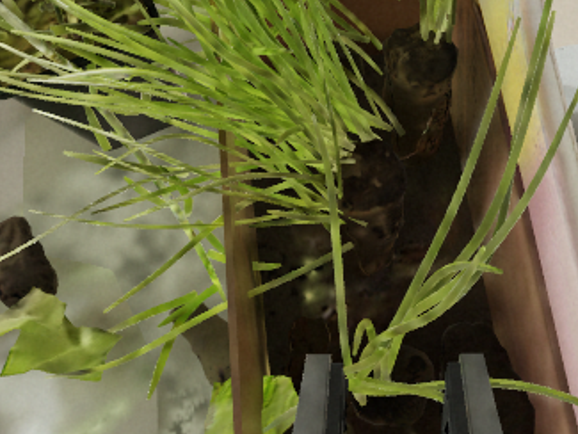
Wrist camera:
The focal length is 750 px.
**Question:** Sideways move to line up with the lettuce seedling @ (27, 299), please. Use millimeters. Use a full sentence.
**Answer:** The left/right displacement of the lettuce seedling @ (27, 299) relative to the tool tip is 130 mm left.

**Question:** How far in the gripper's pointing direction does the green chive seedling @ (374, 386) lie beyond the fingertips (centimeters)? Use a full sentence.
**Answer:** Along where the gripper points, the separation between its tips and the green chive seedling @ (374, 386) is 6.1 cm.

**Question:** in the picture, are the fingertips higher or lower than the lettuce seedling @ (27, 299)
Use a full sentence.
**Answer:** The fingertips are lower in the picture.

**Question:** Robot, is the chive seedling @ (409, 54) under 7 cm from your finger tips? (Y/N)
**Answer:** N.

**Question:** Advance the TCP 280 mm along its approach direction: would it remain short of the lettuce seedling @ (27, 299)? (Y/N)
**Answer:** N.

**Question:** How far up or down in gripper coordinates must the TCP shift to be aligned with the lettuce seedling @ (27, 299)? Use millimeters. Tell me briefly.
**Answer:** Go 76 mm down.

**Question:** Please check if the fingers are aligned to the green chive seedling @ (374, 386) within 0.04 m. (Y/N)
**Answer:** N.

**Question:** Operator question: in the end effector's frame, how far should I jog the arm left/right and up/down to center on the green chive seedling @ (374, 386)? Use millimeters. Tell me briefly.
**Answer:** The gripper should go 4 mm left and 60 mm down.

